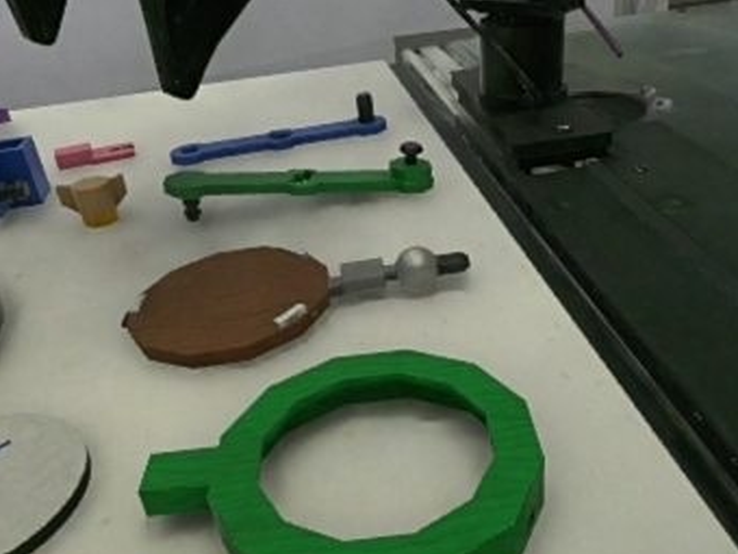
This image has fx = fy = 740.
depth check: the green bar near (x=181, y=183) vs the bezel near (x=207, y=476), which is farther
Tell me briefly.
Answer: I'd go with the green bar.
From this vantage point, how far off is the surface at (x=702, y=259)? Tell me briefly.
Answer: It's 362mm away.
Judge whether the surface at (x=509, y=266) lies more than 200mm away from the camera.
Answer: Yes
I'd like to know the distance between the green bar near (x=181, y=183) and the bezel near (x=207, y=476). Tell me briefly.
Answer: Looks like 251mm.
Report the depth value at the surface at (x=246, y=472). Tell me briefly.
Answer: Roughly 238mm from the viewpoint.
